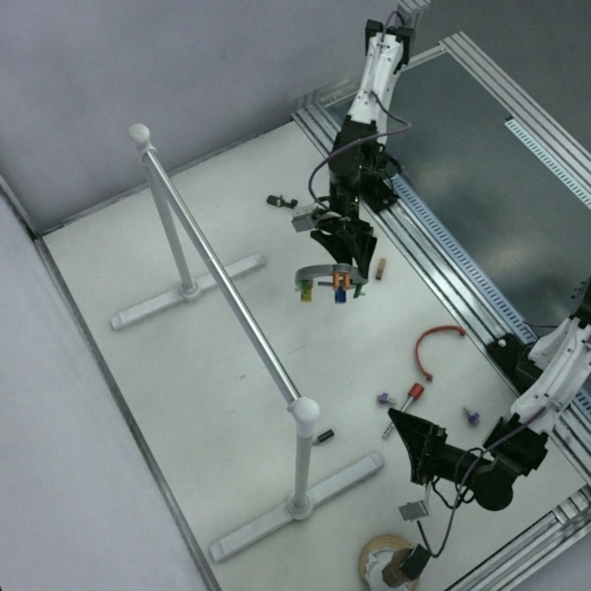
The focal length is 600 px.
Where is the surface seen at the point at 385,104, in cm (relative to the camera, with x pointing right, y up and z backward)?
(19.4, 41.0, -128.9)

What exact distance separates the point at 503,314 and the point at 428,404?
0.928 feet

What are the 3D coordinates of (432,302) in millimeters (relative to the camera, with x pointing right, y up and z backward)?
(314, -15, -1376)

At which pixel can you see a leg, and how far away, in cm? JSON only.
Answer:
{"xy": [383, 555], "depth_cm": 106.1}

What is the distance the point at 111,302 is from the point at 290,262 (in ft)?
1.372

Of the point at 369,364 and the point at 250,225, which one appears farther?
the point at 250,225

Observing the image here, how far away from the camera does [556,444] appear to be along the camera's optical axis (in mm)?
1232

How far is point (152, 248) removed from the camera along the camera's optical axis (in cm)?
142.8

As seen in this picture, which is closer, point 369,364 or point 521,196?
point 369,364

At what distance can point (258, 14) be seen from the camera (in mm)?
1308

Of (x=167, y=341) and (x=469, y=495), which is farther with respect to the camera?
(x=167, y=341)

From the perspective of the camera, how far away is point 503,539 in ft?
3.767

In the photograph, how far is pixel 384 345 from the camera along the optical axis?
132.5 cm

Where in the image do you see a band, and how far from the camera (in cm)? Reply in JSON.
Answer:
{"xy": [450, 327], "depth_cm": 132.7}

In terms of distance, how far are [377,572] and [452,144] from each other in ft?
3.517

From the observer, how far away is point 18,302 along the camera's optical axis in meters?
0.742

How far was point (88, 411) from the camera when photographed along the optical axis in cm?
84.0

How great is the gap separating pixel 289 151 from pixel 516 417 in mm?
925

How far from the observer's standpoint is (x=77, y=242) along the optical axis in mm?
1432
